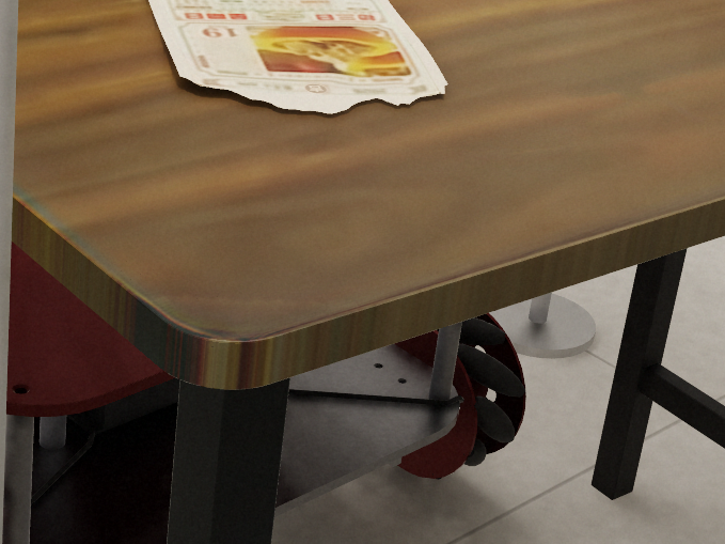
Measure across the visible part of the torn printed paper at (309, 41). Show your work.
True span: about 12.6 cm
Opposite edges: (162, 35), (424, 47)
Span in pixels = sqrt((424 - 162)^2 + (47 - 35)^2) = 262 px
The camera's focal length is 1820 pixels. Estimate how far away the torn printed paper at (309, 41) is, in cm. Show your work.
Depth = focal length * true span / span in pixels = 1820 * 12.6 / 262 = 87.5 cm
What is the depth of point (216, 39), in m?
0.862
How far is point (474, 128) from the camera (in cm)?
81.0
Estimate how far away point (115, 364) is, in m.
1.335
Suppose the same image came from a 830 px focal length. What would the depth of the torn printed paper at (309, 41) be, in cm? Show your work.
Depth = focal length * true span / span in pixels = 830 * 12.6 / 262 = 39.9 cm
